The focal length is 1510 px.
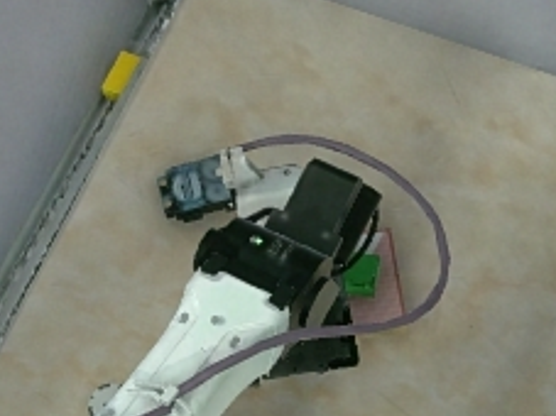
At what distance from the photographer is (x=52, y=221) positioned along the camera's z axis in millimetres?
1385

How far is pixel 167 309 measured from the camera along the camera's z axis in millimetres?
1325

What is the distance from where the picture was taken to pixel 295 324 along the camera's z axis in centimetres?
95.5

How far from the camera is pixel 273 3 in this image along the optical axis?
145.6 centimetres

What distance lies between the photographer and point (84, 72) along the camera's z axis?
4.765ft

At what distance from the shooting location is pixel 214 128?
1401 millimetres

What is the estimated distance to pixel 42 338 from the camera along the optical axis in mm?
1320
